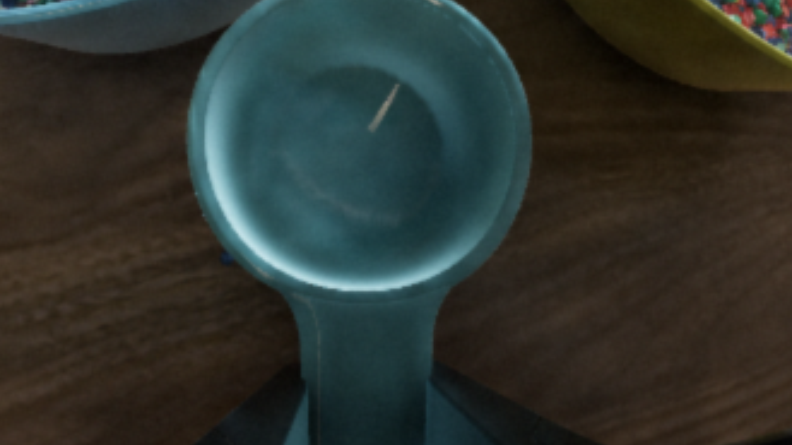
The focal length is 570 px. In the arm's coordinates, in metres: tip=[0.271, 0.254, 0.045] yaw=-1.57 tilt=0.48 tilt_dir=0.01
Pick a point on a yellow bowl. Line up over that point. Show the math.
Yellow bowl: at (684, 37)
Spot straight below the gripper: (341, 382)
Error right in the image: about 0.092 m
Error up in the image: about 0.085 m
Image right, in the arm's axes = (cos(yaw), sin(yaw)) = (cos(-1.57), sin(-1.57)) = (0.001, -1.000)
Image up, in the arm's axes = (-sin(yaw), cos(yaw)) = (1.000, 0.001)
Move = error right * image right + error up * image up = 0.092 * (0.001, -1.000) + 0.085 * (1.000, 0.001) = (0.085, -0.092) m
Target = tip + move = (0.271, 0.254) + (0.085, -0.092) = (0.356, 0.162) m
Distance to move = sqrt(0.085^2 + (-0.092)^2) = 0.125 m
Lined up before the move (within 0.02 m)? 0.125 >= 0.02, so no
